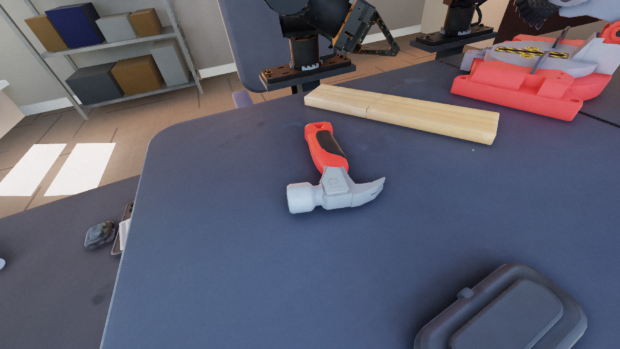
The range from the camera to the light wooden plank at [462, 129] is 31.4 centimetres.
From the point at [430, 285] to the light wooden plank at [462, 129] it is 21.7 centimetres.
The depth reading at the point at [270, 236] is 23.8 centimetres.
